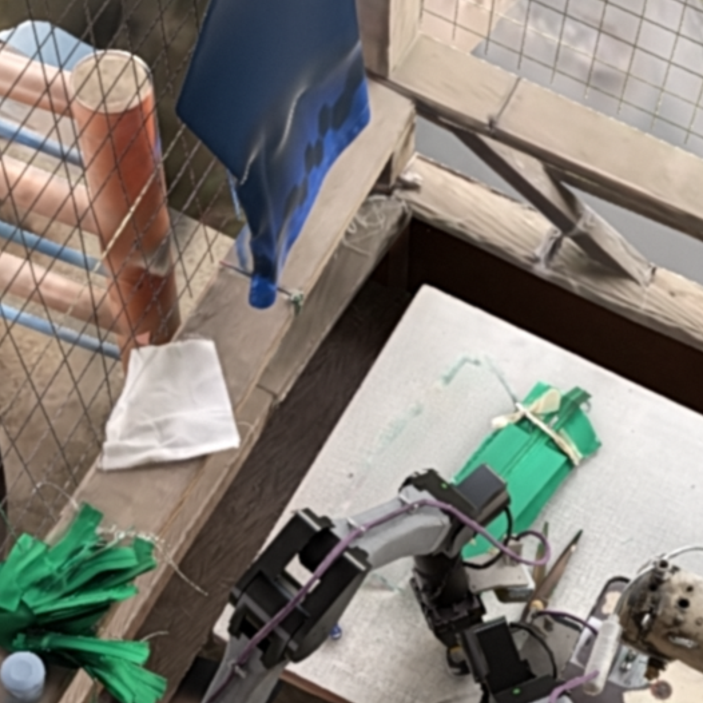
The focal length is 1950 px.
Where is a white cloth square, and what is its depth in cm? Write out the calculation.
Location: (185, 389)
Endpoints: (111, 413), (227, 390)
Size in pixels = √((227 - 111)² + (413 - 390)²) = 118 px
True size ≈ 14.1 cm
Distance = focal length × true size / size in pixels = 1950 × 14.1 / 118 = 233.0 cm
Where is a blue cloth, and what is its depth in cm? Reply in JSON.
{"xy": [282, 145], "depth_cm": 222.5}
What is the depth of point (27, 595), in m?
2.192
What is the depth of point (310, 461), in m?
2.903
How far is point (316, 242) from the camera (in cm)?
244.7
